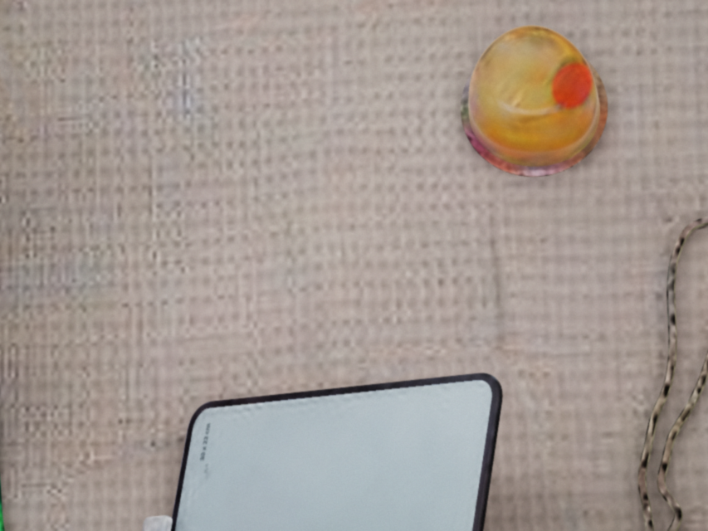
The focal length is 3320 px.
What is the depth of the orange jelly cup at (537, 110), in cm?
191.0
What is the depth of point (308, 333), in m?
1.849
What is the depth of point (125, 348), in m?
1.852
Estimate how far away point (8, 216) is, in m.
1.882
